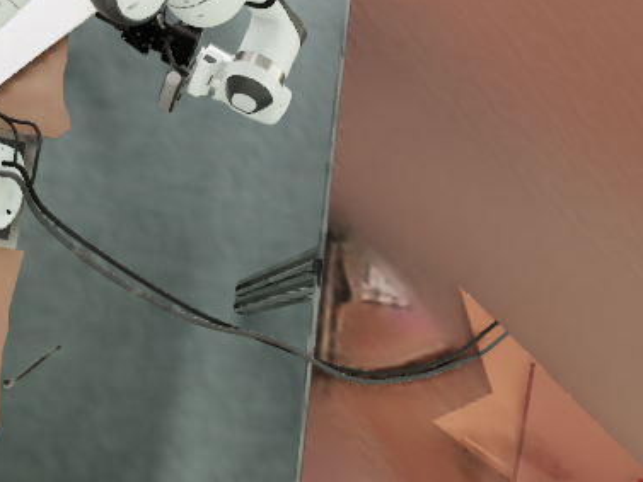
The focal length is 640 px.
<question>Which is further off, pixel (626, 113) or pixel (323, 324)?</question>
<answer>pixel (626, 113)</answer>
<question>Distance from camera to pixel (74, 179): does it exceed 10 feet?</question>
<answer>nope</answer>
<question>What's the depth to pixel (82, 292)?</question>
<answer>5.8 feet</answer>
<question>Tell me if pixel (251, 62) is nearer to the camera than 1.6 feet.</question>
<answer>nope</answer>
